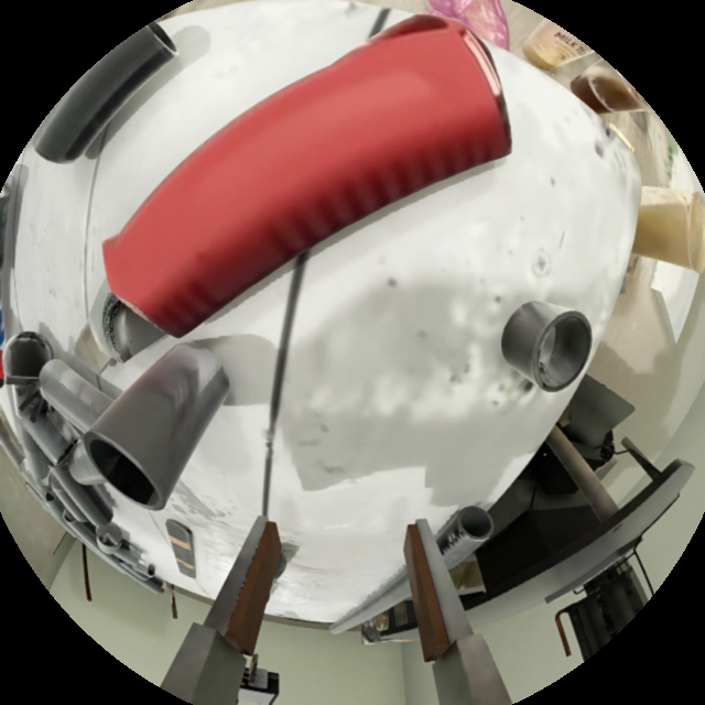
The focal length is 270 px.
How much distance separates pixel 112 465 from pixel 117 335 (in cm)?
4.2

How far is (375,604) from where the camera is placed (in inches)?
6.21

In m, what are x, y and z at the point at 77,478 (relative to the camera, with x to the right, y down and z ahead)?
(-0.152, 0.070, 0.078)

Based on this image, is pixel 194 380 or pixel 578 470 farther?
pixel 578 470

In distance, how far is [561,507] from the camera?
0.290 m

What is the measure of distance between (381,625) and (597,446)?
737 millimetres

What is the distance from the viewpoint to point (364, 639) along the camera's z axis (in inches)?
19.50

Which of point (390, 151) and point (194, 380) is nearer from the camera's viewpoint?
point (390, 151)

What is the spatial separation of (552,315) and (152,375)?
4.14 inches

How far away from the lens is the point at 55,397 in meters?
0.062

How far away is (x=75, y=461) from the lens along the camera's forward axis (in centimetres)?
7.6

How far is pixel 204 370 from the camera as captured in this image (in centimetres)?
6.8

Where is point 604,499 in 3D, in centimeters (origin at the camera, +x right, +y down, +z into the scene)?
(20.9, 12.2, 12.5)

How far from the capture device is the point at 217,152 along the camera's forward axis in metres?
0.040

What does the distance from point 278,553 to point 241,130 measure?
0.121 meters

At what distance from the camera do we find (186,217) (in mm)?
44

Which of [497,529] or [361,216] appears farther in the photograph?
[497,529]
